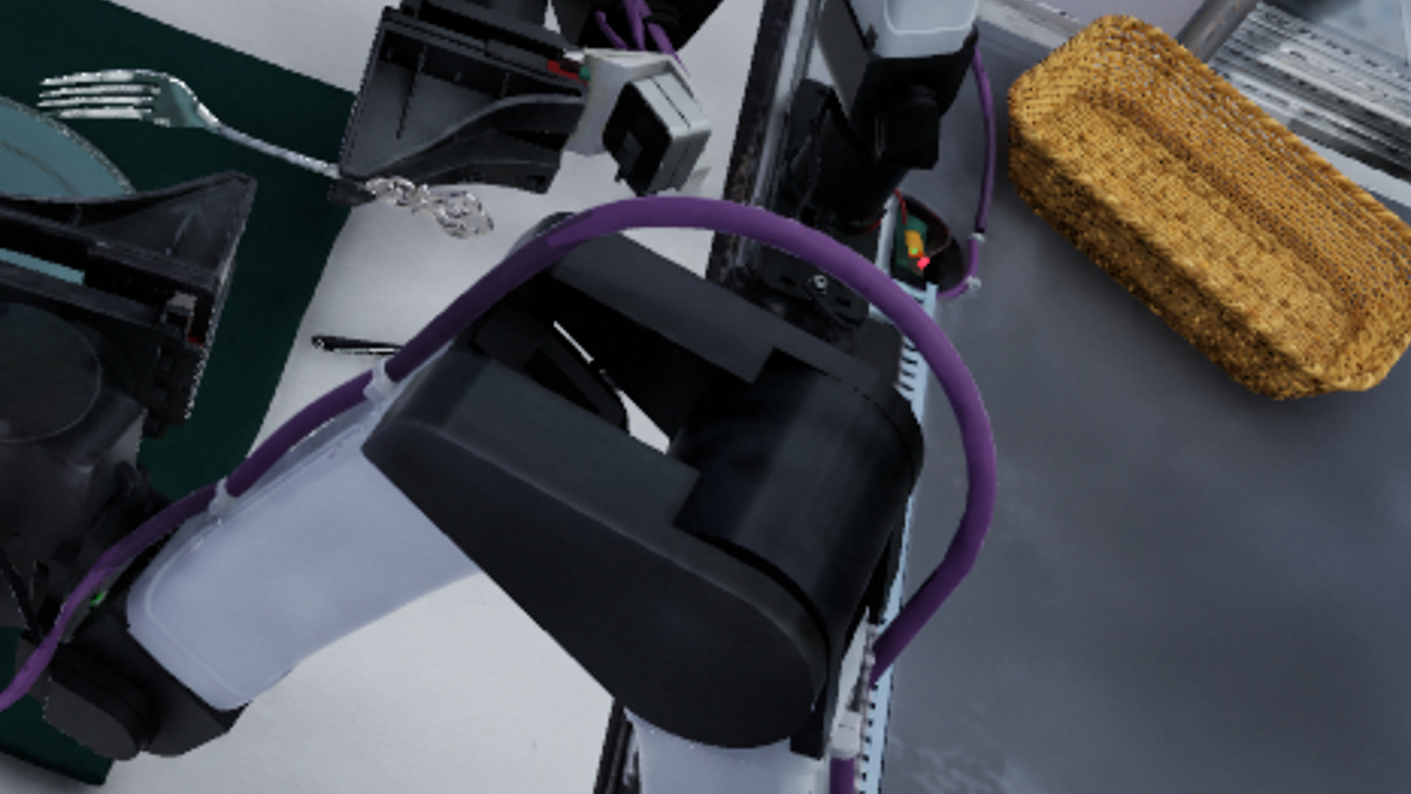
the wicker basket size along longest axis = 300 mm
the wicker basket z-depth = 1090 mm
